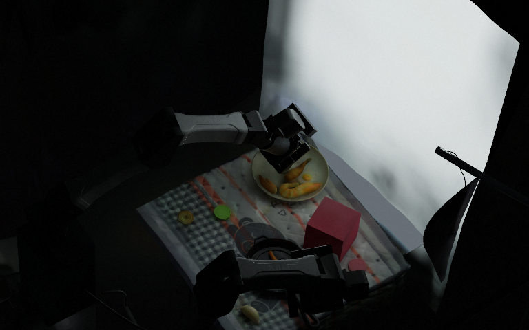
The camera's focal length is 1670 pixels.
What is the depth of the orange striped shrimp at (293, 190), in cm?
423.9
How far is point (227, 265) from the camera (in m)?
3.516
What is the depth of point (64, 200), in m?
3.949
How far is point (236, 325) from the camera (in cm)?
395.4
